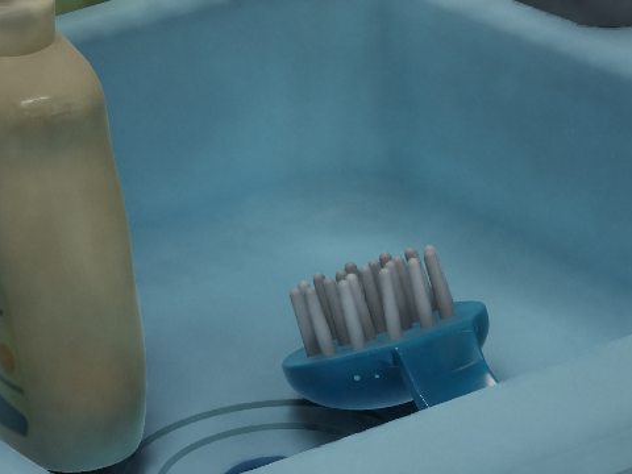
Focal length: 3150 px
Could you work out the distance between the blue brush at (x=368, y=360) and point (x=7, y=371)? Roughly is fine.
7 centimetres
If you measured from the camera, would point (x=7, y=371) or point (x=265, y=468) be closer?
point (x=265, y=468)
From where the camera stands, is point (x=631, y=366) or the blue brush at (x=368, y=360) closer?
point (x=631, y=366)
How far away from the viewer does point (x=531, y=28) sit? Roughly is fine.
63 centimetres
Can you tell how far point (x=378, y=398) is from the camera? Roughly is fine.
59 centimetres
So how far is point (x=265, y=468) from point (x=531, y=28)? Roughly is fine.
19 centimetres
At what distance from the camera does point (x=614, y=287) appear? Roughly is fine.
62 centimetres
